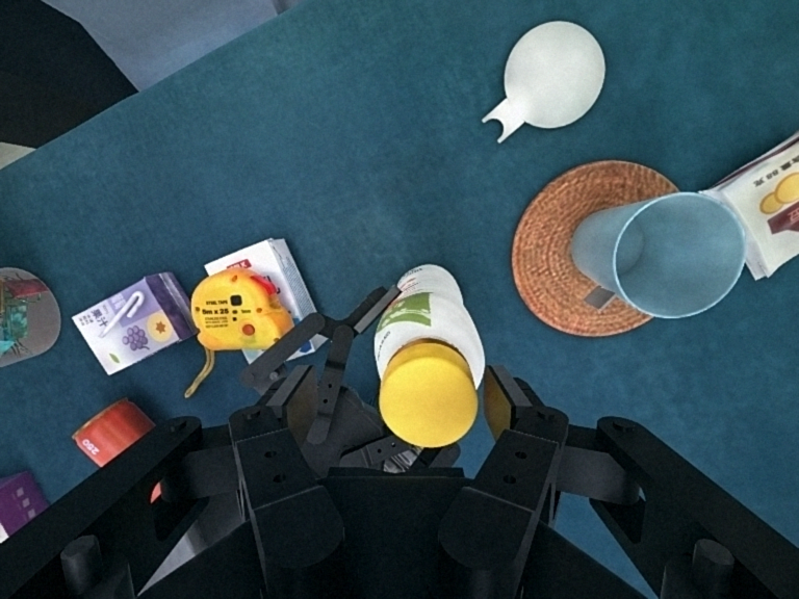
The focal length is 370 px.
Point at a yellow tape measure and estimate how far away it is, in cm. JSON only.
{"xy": [237, 311], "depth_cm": 29.6}
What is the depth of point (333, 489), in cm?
7.9
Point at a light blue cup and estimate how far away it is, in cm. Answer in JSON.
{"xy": [655, 237], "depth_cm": 30.6}
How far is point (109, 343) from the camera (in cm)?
35.1
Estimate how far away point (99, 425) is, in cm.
35.9
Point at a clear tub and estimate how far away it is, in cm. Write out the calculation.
Pixel: (26, 317)
Edges: (30, 272), (30, 357)
Size in the image = 357 − 272 = 85 px
Physical size ≈ 8.6 cm
Depth = focal length × physical size / size in the image = 370 × 8.6 / 85 = 37.4 cm
